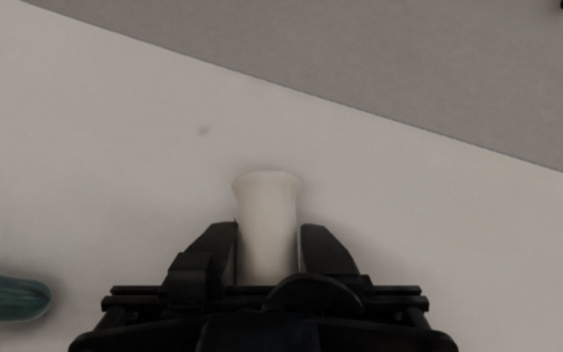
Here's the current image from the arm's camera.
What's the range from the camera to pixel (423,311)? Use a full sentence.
The distance from the camera to pixel (423,311) is 11.6 cm.
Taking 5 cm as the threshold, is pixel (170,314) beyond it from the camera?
yes
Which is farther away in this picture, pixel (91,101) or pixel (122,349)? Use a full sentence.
In terms of distance to the camera, between pixel (91,101) and pixel (122,349) the larger belongs to pixel (91,101).
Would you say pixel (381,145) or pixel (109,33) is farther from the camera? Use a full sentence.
Between pixel (381,145) and pixel (109,33), the more distant from the lens is pixel (109,33).
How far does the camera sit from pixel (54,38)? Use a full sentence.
From the lens, pixel (54,38) is about 24.8 cm away.
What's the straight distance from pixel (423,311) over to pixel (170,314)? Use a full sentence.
The direct distance between pixel (423,311) and pixel (170,314) works out to 7.4 cm.
